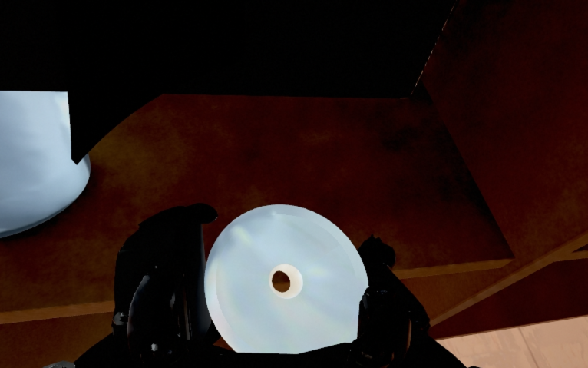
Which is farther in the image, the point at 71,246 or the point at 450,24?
the point at 450,24

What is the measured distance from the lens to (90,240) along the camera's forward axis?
0.259m

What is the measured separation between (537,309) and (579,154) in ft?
2.019

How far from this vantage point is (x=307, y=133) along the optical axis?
0.355 m

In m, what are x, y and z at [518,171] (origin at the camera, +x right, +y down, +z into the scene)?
(0.188, -0.010, 0.308)

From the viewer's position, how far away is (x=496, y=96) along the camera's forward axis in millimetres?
328

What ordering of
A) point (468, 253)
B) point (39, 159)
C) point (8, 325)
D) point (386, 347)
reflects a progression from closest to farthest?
point (386, 347)
point (39, 159)
point (468, 253)
point (8, 325)

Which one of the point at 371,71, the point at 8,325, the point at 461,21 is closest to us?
the point at 371,71

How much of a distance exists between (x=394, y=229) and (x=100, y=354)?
25.2 cm

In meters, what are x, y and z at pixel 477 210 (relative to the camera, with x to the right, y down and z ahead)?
(0.169, 0.024, 0.337)

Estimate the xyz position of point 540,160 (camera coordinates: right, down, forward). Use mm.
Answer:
(192, -19, 288)

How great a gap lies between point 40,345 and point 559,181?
0.685m

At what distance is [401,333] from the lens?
0.080 meters

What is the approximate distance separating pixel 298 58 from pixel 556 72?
317 millimetres

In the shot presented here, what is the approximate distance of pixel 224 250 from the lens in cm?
12.4

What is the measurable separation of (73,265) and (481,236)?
32.1 cm

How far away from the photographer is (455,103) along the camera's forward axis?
381mm

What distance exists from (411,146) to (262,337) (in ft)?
0.980

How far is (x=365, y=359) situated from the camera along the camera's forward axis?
7.2cm

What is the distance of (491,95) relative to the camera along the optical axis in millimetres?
333

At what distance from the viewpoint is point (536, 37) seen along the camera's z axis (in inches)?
11.29

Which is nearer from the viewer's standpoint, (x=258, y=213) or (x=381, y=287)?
(x=381, y=287)
